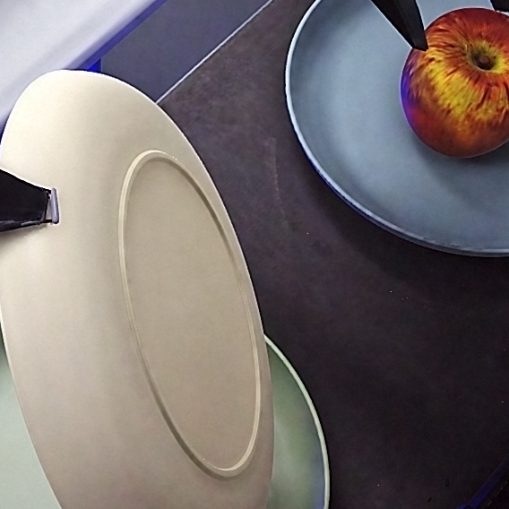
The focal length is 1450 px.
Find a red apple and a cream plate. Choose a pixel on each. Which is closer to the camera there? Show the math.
Red apple: pixel (450, 89), depth ≈ 72.6 cm
Cream plate: pixel (99, 405), depth ≈ 44.9 cm
Compare the depths: 44.9 < 72.6
Answer: cream plate
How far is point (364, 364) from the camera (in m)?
0.711
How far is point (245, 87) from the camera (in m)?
0.804
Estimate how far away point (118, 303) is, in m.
0.469
